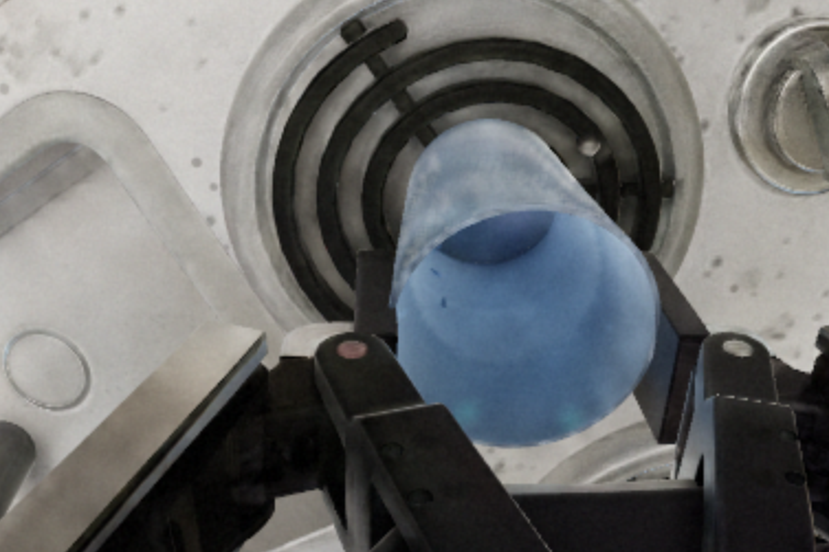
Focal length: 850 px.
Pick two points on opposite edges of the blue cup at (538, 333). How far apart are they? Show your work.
Actual size ≈ 6.1 cm
Edges: (409, 186), (609, 413)
Size in pixels = √((609 − 409)² + (413 − 186)²) = 303 px
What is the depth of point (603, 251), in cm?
16.5
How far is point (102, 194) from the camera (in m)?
0.310
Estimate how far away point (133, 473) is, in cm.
8.9
